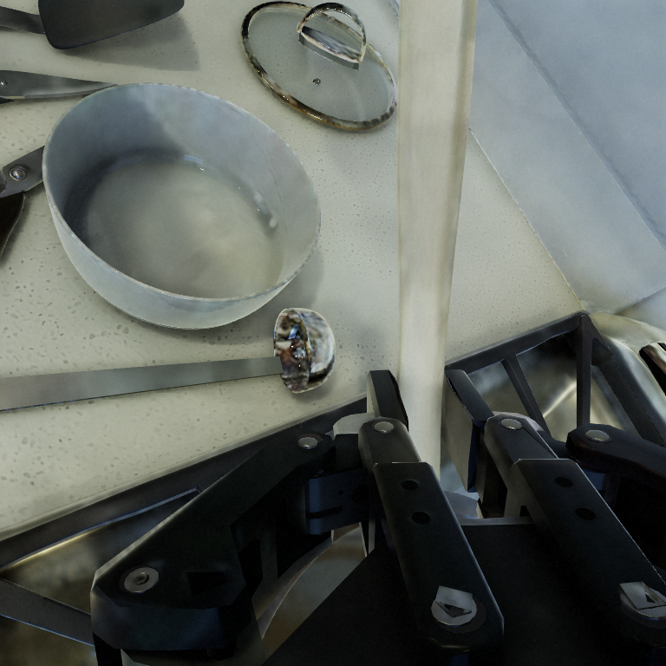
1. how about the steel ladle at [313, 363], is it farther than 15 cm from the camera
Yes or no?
Yes
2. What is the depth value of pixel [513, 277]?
54.4 cm
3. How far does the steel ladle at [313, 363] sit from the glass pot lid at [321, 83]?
32.7 cm
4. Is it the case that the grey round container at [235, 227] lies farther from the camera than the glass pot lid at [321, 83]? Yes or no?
No
